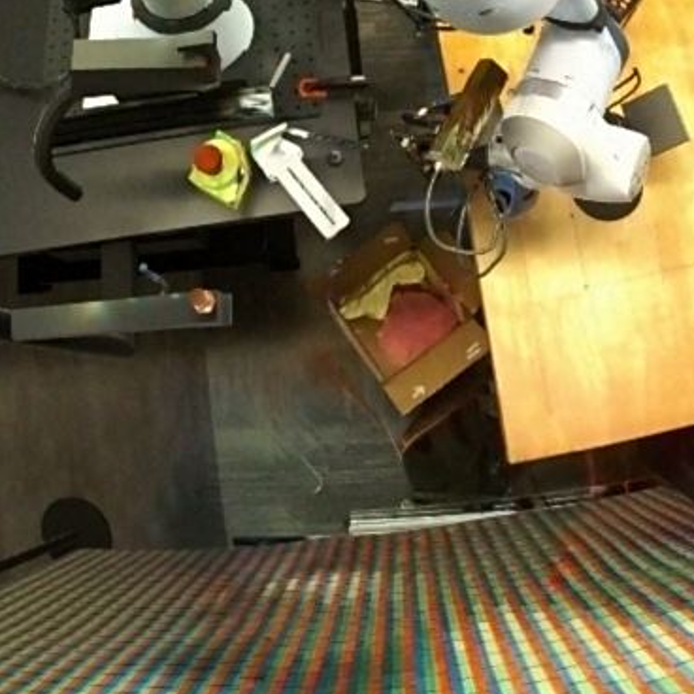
Question: Seen from the camera, which is farther off, the black basket at 619,19 or the white bracket at 268,149?
Answer: the white bracket

Question: Seen from the camera, which is farther off, pixel 95,78 or pixel 528,242?
Answer: pixel 528,242

Question: Seen from the camera, which is farther off, the emergency stop button at 214,166 or pixel 16,95?
Answer: pixel 16,95

Question: Seen from the camera, which is farther off, pixel 208,65 or pixel 185,219?
Answer: pixel 185,219

Question: the depth at pixel 561,434?
Answer: 886 mm

Question: Less than 2000 mm between the lens and pixel 87,100?
Answer: yes

Question: Distance between pixel 16,95 and the white bracket at 268,149 please
Answer: 460 mm

Question: The black basket at 619,19 from the emergency stop button at 214,166, distance?
Answer: 573 mm

